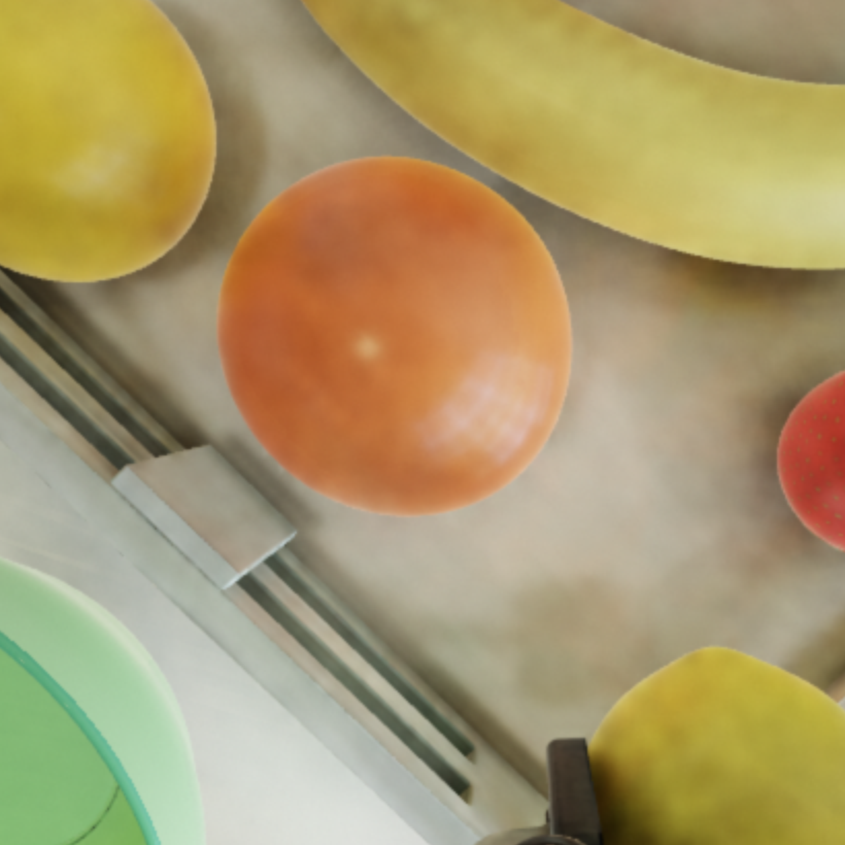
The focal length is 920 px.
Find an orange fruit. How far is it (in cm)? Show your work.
Position in the image: (400, 301)
Endpoints: (393, 157), (393, 515)
Apparent size = 515 - 157 = 358 px
True size ~ 6.6 cm
Depth = focal length * true size / apparent size = 920 * 6.6 / 358 = 17.0 cm
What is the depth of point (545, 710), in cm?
24.0
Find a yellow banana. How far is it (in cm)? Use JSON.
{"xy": [619, 132], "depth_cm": 18.2}
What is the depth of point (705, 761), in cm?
13.8
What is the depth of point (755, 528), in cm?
23.3
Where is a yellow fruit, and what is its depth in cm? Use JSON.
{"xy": [25, 56], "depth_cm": 16.1}
